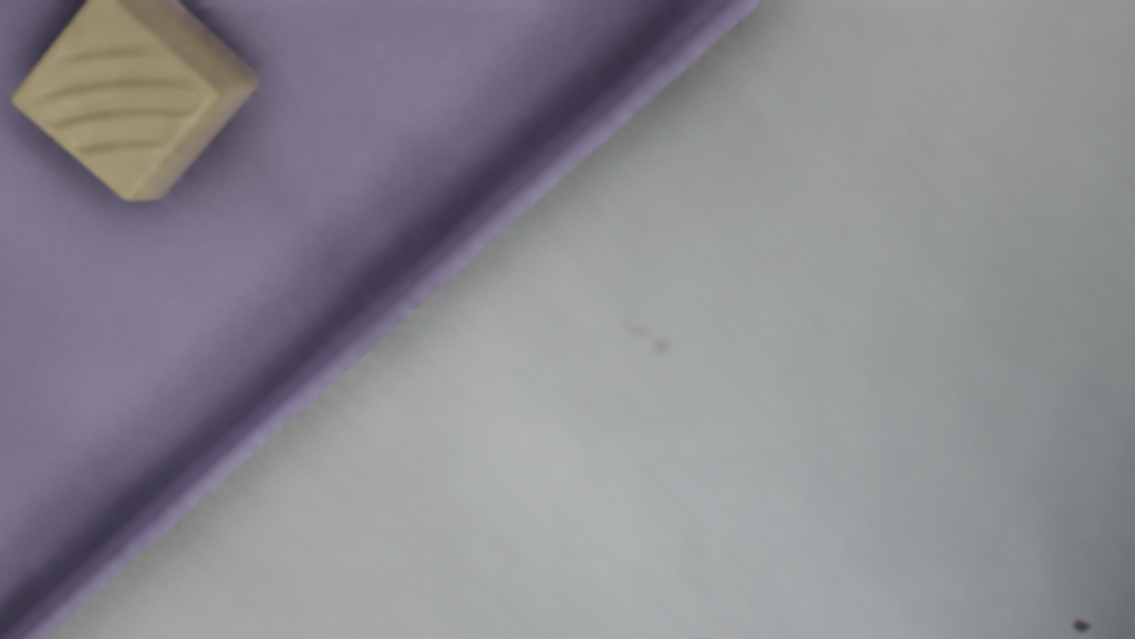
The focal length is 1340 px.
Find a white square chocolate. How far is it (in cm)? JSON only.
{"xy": [119, 57], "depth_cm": 19.4}
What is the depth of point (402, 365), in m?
0.228
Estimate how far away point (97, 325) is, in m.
0.225
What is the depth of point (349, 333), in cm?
21.3
